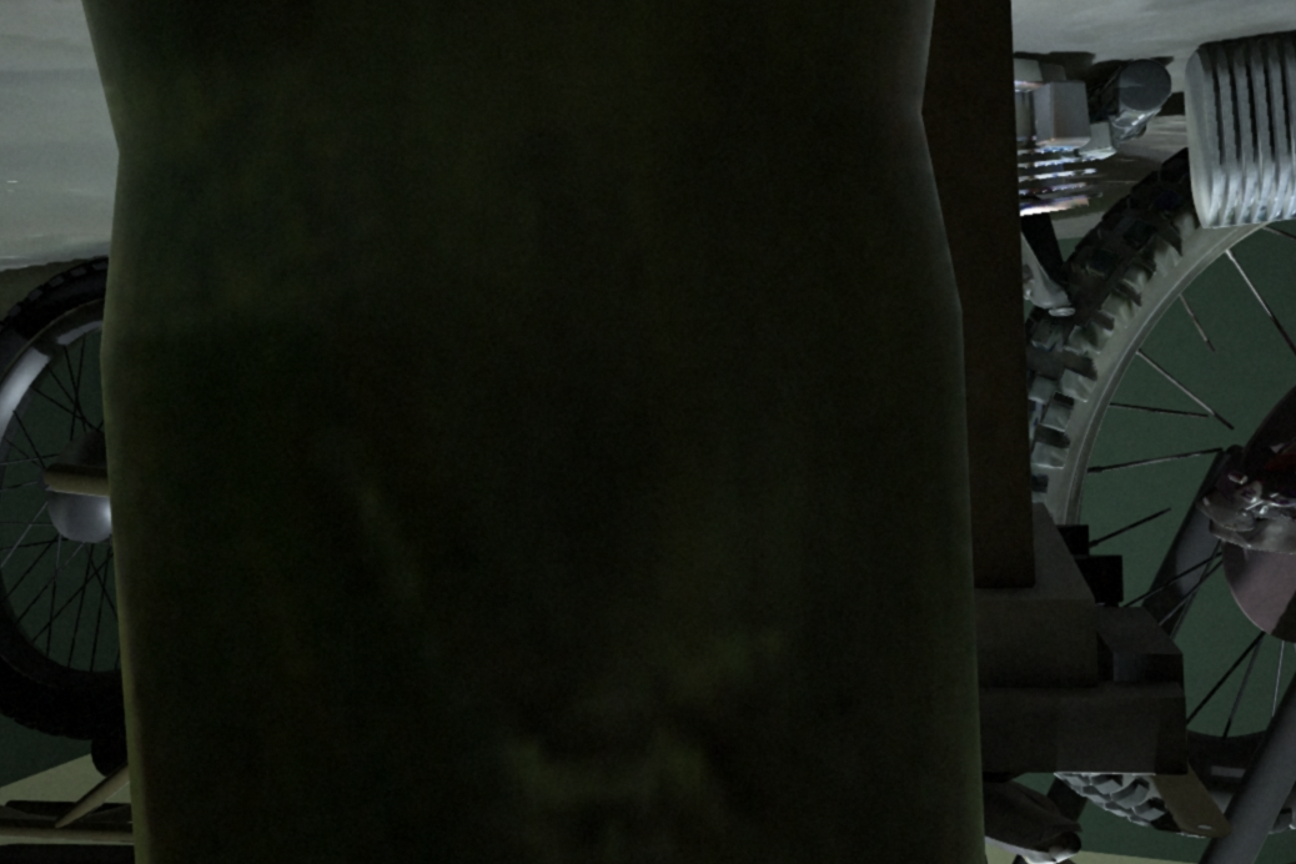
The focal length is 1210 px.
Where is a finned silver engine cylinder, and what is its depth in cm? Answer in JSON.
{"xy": [1252, 104], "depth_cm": 81.6}
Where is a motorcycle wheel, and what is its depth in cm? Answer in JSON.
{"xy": [1095, 346], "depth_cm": 95.1}
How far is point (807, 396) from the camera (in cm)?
6.2
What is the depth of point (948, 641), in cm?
7.1
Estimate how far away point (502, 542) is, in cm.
5.8
